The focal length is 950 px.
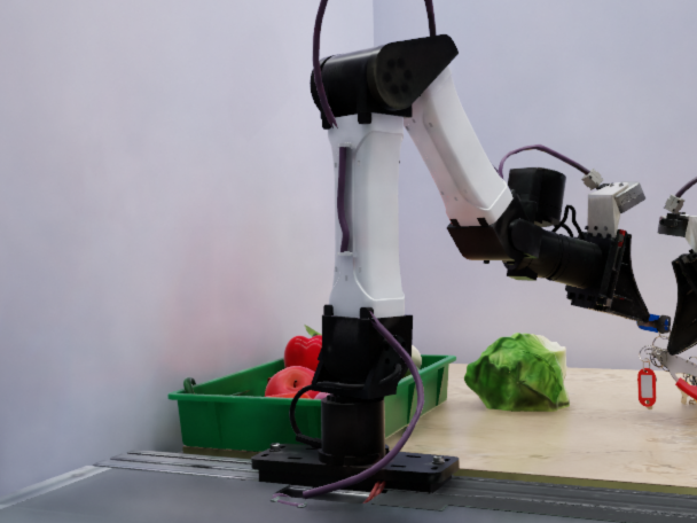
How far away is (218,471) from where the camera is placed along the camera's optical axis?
0.973 m

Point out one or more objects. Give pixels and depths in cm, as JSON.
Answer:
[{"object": "grey keyring", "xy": [694, 390], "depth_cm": 114.5}]

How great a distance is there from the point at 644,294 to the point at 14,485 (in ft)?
3.485

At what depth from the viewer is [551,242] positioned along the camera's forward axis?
3.621 feet

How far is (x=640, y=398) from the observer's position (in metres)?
1.181

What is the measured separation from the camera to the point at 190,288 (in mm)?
1200

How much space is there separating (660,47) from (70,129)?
994 millimetres

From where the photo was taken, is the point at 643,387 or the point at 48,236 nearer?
the point at 48,236

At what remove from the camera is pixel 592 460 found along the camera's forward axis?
38.88 inches

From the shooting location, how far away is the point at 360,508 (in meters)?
0.819

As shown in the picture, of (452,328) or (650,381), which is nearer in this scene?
(650,381)

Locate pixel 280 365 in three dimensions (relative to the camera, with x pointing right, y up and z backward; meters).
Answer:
(-0.097, -0.148, -1.344)

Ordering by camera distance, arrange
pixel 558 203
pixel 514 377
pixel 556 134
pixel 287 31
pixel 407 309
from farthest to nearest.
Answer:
pixel 407 309 > pixel 556 134 > pixel 287 31 > pixel 514 377 > pixel 558 203

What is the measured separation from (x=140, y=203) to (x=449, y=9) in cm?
81.6

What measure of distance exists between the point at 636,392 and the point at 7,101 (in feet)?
3.071

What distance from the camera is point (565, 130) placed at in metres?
1.617

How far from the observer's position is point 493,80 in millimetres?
1665

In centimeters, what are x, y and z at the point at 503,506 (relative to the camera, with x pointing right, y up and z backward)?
(13.5, -21.2, -81.2)
